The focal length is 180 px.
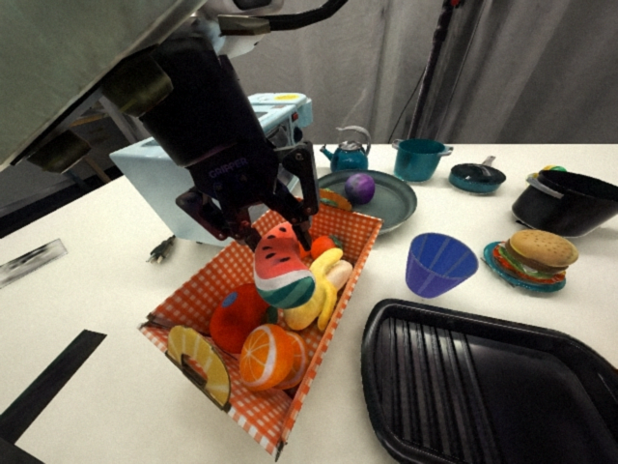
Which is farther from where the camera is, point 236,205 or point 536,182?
point 536,182

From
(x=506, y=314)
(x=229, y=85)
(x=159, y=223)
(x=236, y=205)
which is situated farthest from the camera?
(x=159, y=223)

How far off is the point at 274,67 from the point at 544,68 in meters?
1.233

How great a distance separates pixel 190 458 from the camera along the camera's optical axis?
18.8 centimetres

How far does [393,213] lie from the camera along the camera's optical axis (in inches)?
16.63

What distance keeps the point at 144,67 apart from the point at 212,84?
61 millimetres

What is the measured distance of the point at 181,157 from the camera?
12.5 cm

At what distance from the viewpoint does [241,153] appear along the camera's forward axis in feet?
0.471

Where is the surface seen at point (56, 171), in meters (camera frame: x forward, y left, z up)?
(0.087, 0.119, 0.029)

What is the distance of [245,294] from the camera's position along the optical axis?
0.224 m

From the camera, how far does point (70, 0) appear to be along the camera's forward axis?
1.63 inches

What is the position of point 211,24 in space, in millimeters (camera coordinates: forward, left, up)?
(107, 56, 120)

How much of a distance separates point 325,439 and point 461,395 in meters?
0.153

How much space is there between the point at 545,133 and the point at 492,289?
128.4cm

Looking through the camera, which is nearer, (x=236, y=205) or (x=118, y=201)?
(x=236, y=205)

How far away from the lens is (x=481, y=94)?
907 mm

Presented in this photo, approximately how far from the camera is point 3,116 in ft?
0.199
